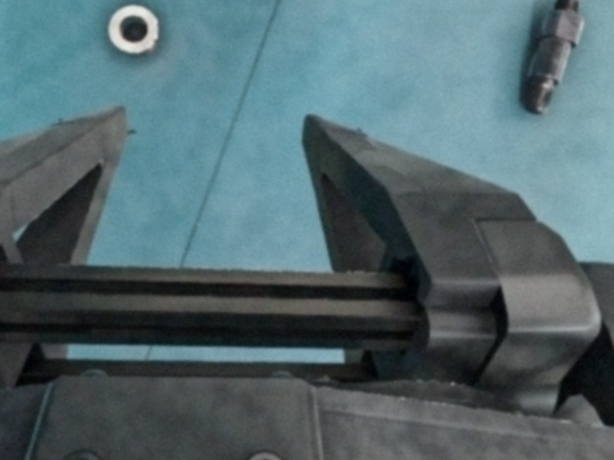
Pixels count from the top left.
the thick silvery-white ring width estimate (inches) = 1.1
